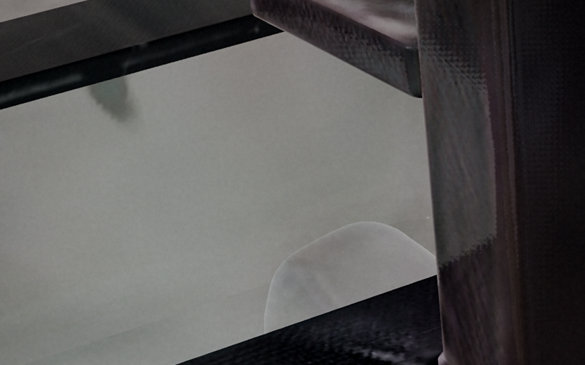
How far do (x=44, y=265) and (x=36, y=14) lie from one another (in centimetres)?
14.8

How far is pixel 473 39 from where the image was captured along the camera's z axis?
0.44 metres

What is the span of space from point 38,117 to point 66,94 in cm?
1.8

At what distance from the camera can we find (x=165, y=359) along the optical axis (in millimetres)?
836

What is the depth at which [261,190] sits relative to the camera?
0.87 metres

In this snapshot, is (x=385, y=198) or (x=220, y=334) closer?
(x=220, y=334)

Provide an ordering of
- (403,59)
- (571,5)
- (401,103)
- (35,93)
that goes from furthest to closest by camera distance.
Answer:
1. (401,103)
2. (35,93)
3. (403,59)
4. (571,5)

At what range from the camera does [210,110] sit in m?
0.85

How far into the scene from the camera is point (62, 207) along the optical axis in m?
0.83

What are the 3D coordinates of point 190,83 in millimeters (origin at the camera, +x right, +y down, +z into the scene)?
(-54, -52, 840)

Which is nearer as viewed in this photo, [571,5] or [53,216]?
[571,5]

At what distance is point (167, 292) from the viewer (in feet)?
2.82

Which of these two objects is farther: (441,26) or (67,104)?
(67,104)

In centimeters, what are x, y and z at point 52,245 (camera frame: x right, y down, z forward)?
(-12.5, 3.3, 83.0)

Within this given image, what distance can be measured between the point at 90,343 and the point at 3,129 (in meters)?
0.12

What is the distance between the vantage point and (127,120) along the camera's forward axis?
83.0cm

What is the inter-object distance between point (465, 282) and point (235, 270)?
15.69 inches

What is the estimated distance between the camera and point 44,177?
819 millimetres

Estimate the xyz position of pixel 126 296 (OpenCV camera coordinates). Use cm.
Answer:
(-8.9, 6.1, 85.1)

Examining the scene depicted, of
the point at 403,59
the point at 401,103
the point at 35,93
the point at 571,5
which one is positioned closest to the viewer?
the point at 571,5

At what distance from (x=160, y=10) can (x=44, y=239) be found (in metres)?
0.14

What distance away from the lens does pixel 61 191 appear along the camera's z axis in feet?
2.70

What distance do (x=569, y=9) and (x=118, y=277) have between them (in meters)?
0.46
